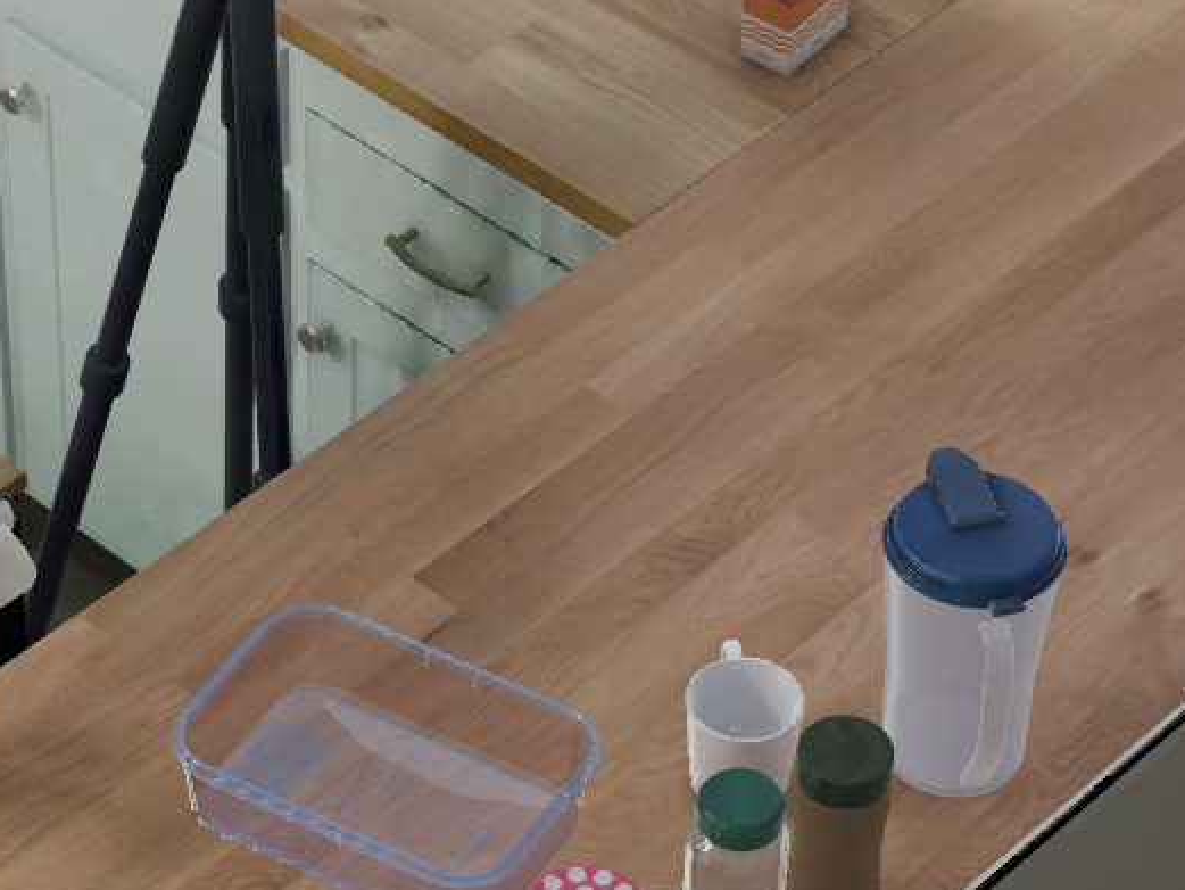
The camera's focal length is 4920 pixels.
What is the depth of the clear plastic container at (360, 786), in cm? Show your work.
True size ≈ 27.8 cm
Opposite edges: (204, 684), (561, 846)
Size in the image = √((561 - 204)² + (846 - 684)²) = 392 px
Depth = focal length · true size / size in the image = 4920 · 27.8 / 392 = 348.9 cm
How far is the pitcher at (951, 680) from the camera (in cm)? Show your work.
True size ≈ 10.4 cm
Opposite edges: (885, 672), (1032, 690)
Size in the image = √((1032 - 885)² + (690 - 672)²) = 148 px
Depth = focal length · true size / size in the image = 4920 · 10.4 / 148 = 345.7 cm
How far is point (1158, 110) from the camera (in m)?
4.122
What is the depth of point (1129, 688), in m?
3.602
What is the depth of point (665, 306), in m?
3.908
